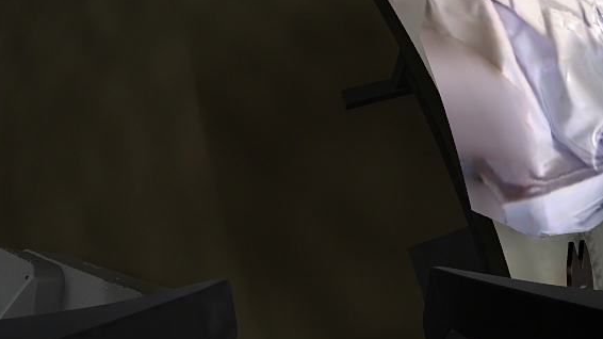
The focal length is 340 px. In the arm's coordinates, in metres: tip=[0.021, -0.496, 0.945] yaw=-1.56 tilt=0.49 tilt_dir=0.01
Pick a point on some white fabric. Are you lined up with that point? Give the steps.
White fabric: pixel (500, 30)
Spot straight below the gripper: (329, 278)
Error right in the image ≈ 0.111 m
Error up in the image ≈ 0.155 m
Image right, in the arm's axes = (cos(yaw), sin(yaw)) = (cos(-1.56), sin(-1.56)) = (0.011, -1.000)
Image up, in the arm's axes = (-sin(yaw), cos(yaw)) = (1.000, 0.011)
Move = error right × image right + error up × image up = 0.111 × (0.011, -1.000) + 0.155 × (1.000, 0.011) = (0.156, -0.109) m
Target = tip + move = (0.021, -0.496) + (0.156, -0.109) = (0.177, -0.605) m
Distance to move = √(0.156² + (-0.109)²) = 0.190 m
Lined up (within 0.02 m)? 0.190 ≥ 0.02, so no
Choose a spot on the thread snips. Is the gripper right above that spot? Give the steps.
Thread snips: pixel (584, 269)
Spot straight below the gripper: (329, 278)
Error right in the image ≈ 0.174 m
Error up in the image ≈ 0.002 m
Image right, in the arm's axes = (cos(yaw), sin(yaw)) = (cos(-1.56), sin(-1.56)) = (0.011, -1.000)
Image up, in the arm's axes = (-sin(yaw), cos(yaw)) = (1.000, 0.011)
Move = error right × image right + error up × image up = 0.174 × (0.011, -1.000) + 0.002 × (1.000, 0.011) = (0.004, -0.174) m
Target = tip + move = (0.021, -0.496) + (0.004, -0.174) = (0.025, -0.670) m
Distance to move = √(0.004² + (-0.174)²) = 0.174 m
Lined up (within 0.02 m)? 0.174 ≥ 0.02, so no
